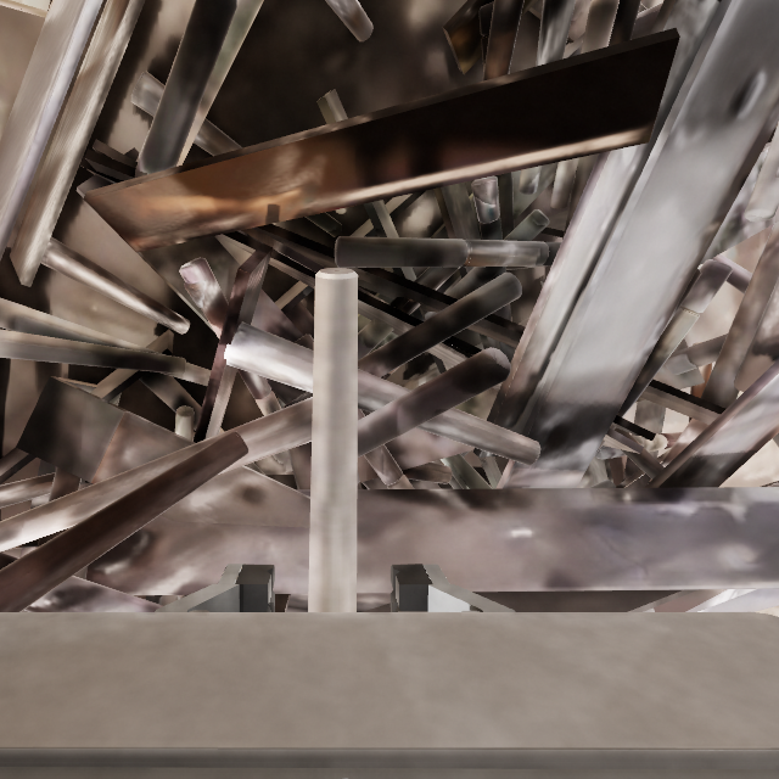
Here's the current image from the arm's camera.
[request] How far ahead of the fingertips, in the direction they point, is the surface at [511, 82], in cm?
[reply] 1.5 cm or so.
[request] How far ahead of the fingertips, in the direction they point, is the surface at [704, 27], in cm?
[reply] 2.9 cm or so.
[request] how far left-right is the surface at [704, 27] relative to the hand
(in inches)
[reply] Close to 5.4 in to the right.
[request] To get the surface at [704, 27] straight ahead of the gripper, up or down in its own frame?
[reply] The gripper should go up.
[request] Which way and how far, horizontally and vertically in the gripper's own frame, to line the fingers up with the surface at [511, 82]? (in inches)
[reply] It's 2.4 in to the right and 6.6 in up in the gripper's frame.
